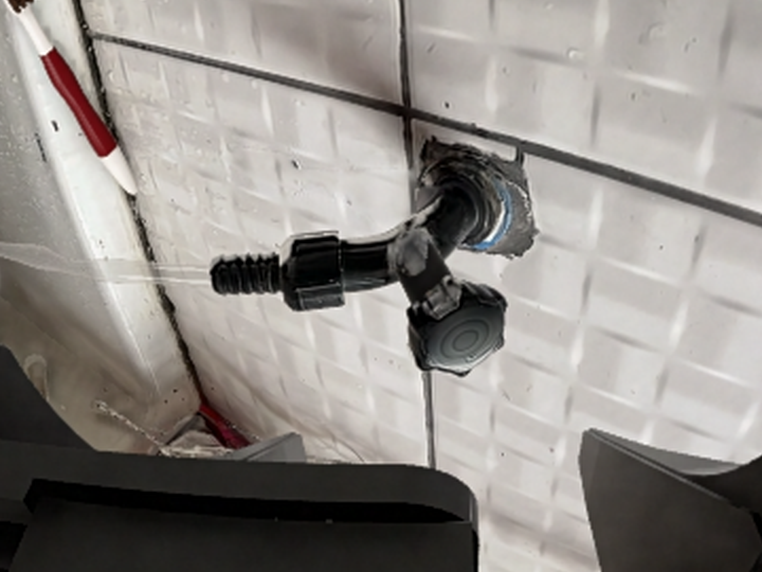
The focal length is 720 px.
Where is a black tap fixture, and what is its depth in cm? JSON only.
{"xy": [460, 323], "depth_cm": 20.3}
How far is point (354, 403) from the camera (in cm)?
42.0
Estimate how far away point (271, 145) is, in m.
0.330
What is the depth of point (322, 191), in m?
0.327
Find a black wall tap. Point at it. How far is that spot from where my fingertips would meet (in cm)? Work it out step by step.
Where the fingertips would meet: pixel (443, 448), depth ≈ 16.1 cm
Black wall tap: pixel (475, 219), depth ≈ 26.2 cm
Forward = object depth − fingertip depth = 26.2 − 16.1 = 10.1 cm
Right of the fingertips ≈ 1.5 cm
Down from the fingertips ≈ -5.3 cm
Total distance = √(forward² + right² + down²) = √(10.1² + 1.5² + (-5.3)²) = 11.5 cm
